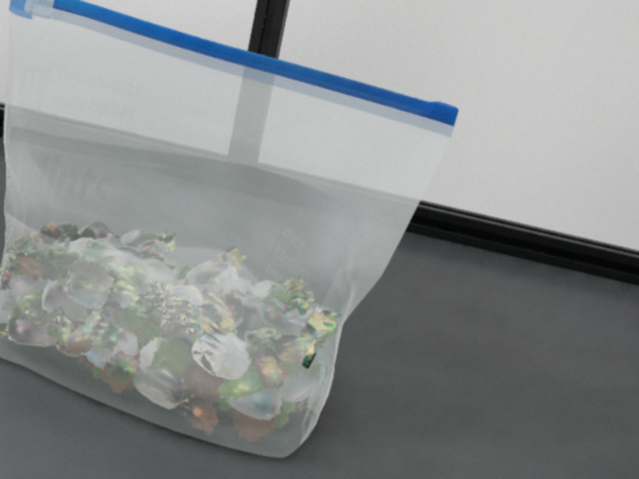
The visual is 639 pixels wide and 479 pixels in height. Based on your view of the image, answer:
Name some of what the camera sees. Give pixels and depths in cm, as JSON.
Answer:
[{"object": "clear resealable bag", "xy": [273, 176], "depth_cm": 41.9}]

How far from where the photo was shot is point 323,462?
0.45 metres

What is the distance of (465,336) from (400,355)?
5.9cm

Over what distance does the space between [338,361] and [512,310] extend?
0.16 m

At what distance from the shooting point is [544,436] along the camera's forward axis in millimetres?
511

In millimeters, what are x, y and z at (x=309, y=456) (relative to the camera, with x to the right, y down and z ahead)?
(-4, 90, 448)

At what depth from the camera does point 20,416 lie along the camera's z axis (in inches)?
16.94

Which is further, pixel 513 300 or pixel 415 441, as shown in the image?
pixel 513 300

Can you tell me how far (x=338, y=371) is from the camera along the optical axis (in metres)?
0.53

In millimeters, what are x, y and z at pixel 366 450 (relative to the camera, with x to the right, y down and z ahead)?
(20, 90, 463)

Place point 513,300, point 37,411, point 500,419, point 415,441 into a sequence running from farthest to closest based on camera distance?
point 513,300 > point 500,419 > point 415,441 > point 37,411

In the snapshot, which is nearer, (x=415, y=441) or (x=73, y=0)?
(x=73, y=0)

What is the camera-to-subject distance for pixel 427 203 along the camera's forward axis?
2.526 ft

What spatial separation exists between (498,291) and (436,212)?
9.1 cm

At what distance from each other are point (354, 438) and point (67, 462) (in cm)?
12.7

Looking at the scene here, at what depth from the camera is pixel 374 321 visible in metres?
0.60

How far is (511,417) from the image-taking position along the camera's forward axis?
0.52 m

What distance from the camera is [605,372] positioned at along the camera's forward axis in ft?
1.97
